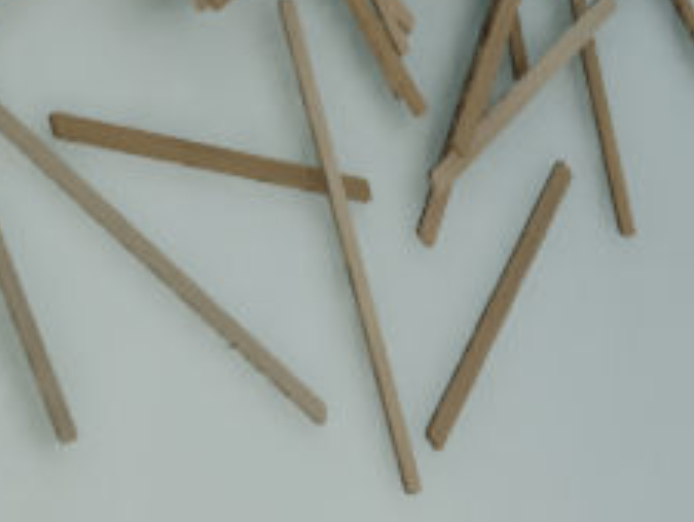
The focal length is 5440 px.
Can you tell me whether the spot at (47, 375) or the spot at (569, 183) is closer to the camera? -> The spot at (47, 375)
How far does the spot at (115, 227) sit from the spot at (195, 301)? -> 0.026 m
How far is it from the spot at (350, 220) over to the spot at (569, 183)? -> 0.098 m
Camera-to-spot at (467, 396) range? -> 1.155 m
Let me know the depth of the spot at (405, 433). -> 1.130 m
the depth at the spot at (115, 227)? -> 1.069 m
